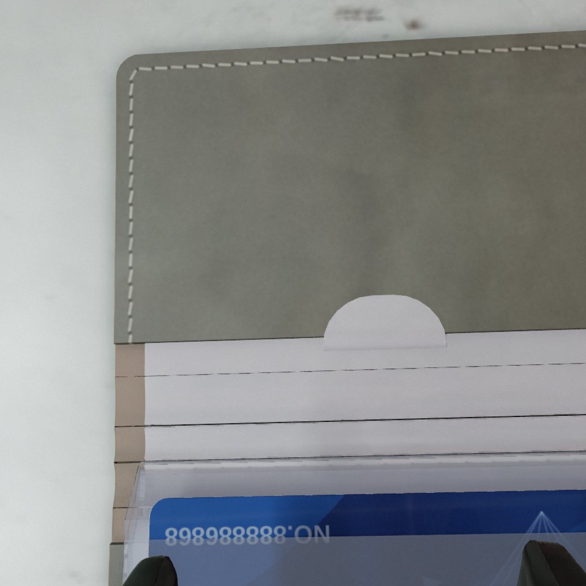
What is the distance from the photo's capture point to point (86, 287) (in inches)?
6.09

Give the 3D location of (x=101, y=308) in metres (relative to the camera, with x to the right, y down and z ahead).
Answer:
(-0.039, 0.003, 0.153)

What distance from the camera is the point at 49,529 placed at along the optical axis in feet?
0.48

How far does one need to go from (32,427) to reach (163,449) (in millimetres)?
27

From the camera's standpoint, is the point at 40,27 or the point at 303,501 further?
the point at 40,27

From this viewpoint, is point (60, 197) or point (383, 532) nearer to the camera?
point (383, 532)

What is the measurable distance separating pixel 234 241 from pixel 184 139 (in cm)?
2.3

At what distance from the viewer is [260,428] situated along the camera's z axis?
14.3cm

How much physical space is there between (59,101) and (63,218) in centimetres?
2.7

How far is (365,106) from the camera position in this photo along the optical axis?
14.7 cm

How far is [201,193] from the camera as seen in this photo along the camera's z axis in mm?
148

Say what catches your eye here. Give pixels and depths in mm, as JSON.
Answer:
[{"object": "blue card", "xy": [271, 510], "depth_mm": 133}]

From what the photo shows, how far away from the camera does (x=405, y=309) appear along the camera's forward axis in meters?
0.14

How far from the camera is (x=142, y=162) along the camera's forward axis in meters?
0.15

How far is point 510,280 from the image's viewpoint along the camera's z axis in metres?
0.14

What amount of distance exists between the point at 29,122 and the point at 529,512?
0.416ft

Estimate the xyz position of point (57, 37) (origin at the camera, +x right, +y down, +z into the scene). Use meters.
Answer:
(-0.052, -0.056, 0.166)
